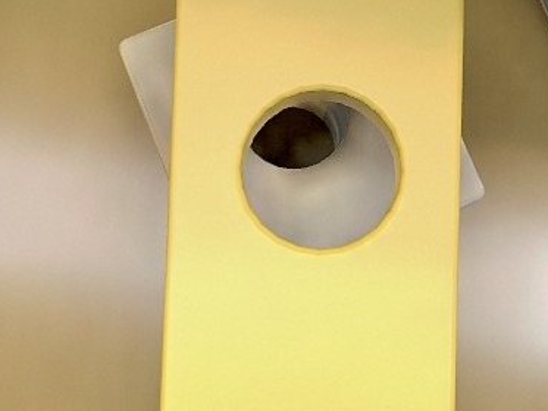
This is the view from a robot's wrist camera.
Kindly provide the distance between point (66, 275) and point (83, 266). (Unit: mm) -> About 2 millimeters.
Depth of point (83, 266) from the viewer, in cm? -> About 13.9 centimeters.
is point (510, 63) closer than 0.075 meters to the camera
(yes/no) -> No.
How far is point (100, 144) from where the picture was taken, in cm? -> About 14.0 centimeters.
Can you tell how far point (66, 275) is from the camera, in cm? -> About 13.9 centimeters.
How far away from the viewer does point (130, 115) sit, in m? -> About 0.141 meters.
